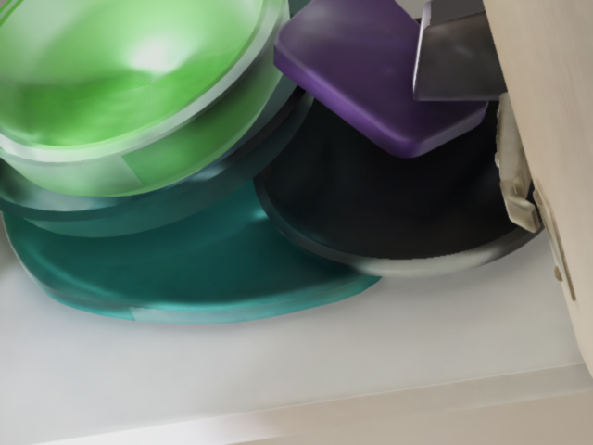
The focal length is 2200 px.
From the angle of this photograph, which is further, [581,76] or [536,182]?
[536,182]

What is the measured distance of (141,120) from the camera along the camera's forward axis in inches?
44.16

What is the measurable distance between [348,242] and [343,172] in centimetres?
4.8

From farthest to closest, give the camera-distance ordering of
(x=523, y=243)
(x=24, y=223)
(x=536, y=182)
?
(x=24, y=223) > (x=523, y=243) > (x=536, y=182)

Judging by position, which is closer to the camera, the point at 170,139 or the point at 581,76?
the point at 581,76

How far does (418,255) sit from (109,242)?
168 mm

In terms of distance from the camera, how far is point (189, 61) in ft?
3.749

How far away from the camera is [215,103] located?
1057 millimetres

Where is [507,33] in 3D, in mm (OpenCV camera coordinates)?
(77, -69, 803)

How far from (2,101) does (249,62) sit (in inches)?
5.53

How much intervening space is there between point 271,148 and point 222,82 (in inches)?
1.70

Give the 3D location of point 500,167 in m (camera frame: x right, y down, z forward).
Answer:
(0.086, -0.023, 0.926)

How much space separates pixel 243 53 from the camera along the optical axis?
3.521ft

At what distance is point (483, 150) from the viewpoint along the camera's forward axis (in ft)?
3.536

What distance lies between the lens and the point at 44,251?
112.1cm

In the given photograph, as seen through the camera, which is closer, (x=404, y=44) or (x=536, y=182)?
(x=536, y=182)

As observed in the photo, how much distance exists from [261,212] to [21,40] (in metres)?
0.169

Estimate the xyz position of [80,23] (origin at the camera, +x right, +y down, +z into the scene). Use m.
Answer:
(-0.116, -0.107, 1.179)

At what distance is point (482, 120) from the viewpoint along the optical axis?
42.55 inches

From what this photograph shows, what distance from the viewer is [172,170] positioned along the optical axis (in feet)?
3.529

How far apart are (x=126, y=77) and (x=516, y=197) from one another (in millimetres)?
303

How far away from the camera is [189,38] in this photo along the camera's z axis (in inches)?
45.51

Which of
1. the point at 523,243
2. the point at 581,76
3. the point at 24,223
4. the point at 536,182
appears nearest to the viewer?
the point at 581,76
